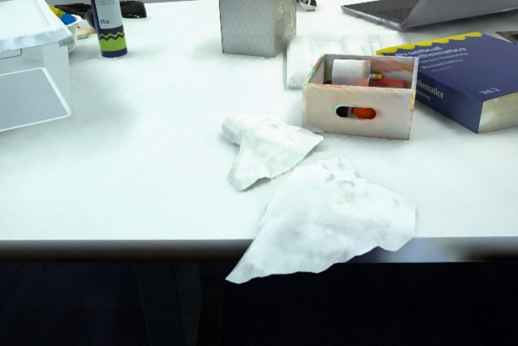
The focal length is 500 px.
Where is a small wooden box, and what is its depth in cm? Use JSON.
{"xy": [326, 103], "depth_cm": 60.9}
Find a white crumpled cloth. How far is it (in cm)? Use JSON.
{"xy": [269, 151], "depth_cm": 56.6}
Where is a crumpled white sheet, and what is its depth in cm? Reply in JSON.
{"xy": [338, 201], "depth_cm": 46.2}
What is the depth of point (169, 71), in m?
0.876
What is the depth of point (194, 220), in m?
0.481
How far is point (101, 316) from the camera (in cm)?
142.8
